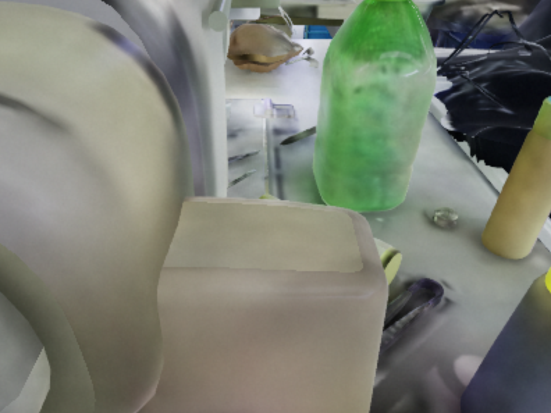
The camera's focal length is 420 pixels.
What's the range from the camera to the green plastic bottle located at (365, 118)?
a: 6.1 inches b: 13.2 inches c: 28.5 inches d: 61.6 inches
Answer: b
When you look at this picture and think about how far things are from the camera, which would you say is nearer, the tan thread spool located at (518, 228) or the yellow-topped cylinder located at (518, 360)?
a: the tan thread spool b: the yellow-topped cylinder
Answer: b
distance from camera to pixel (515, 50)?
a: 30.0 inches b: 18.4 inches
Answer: a
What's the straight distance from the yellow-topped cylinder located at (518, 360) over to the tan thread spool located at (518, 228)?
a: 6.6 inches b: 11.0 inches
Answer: a
